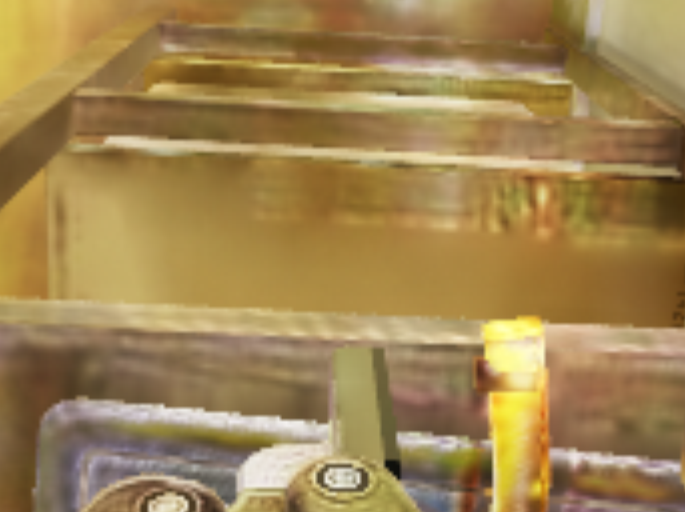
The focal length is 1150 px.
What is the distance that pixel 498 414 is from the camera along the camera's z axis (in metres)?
0.197

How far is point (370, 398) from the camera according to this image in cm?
14.9

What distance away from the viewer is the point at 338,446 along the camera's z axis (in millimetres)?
138

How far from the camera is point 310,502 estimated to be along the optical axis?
0.118 metres

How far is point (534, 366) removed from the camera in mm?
192

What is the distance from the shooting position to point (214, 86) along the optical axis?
849 mm

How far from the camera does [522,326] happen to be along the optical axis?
7.56 inches

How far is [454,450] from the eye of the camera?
0.692 feet
